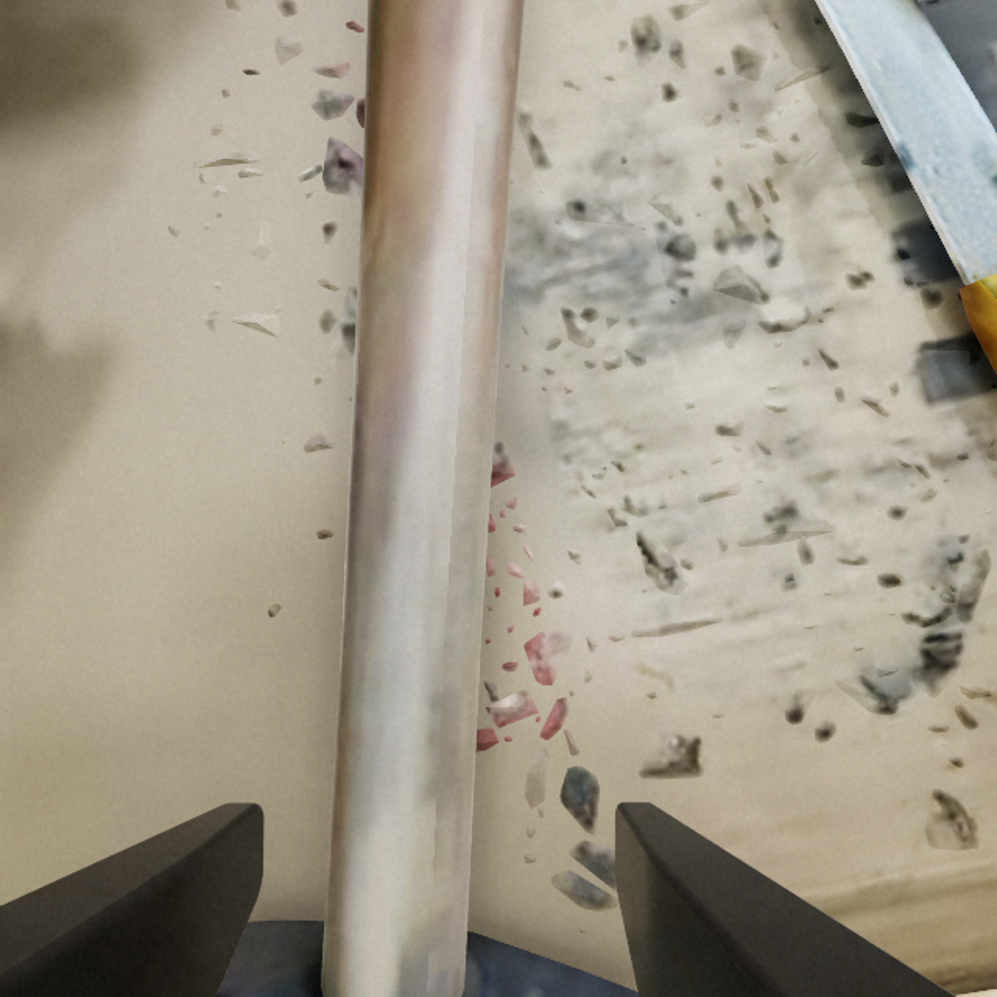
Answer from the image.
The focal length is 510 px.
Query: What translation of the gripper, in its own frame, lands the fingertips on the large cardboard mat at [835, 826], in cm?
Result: right 8.2 centimeters, down 2.9 centimeters, forward 5.3 centimeters
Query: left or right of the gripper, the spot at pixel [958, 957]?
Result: right
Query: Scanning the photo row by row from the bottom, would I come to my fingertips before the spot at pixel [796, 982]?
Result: nope
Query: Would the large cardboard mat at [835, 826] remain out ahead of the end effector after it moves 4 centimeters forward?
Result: yep
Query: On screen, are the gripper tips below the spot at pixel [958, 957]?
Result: nope
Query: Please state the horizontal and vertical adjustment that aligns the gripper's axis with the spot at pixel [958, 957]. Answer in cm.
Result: right 10.9 centimeters, down 5.8 centimeters
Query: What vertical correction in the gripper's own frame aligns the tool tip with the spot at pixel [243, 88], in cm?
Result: up 13.9 centimeters
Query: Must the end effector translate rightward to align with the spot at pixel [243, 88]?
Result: nope
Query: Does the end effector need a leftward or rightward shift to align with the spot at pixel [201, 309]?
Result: left
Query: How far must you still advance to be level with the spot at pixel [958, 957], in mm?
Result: 54 millimeters
